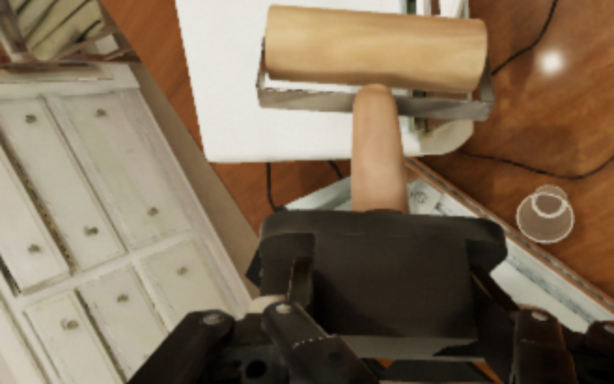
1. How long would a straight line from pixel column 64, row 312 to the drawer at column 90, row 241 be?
25.9 cm.
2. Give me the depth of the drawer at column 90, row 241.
156.7 cm.
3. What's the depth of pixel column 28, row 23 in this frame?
152.2 cm.
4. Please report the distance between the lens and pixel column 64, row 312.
140.5 cm.
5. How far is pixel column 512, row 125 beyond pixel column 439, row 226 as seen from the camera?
30.1 cm.
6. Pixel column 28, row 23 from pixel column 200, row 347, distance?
176.3 cm.
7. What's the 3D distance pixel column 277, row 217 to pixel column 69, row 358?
146.7 cm.
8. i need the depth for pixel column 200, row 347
10.2 cm.
